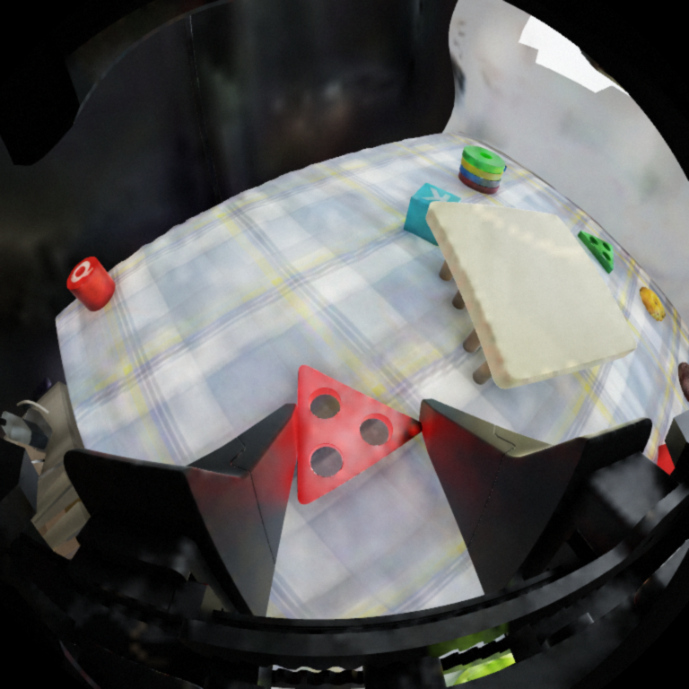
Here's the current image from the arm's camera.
Which is at a greater distance from the camera, the red cylinder at (95, 276) or the tart at (652, 302)?
tart
Does the surface at (348, 280) lie beyond 0.33 m of the camera? Reply YES or NO.
NO.
Camera-to-cream square slab at (566, 302) range in m?
0.119
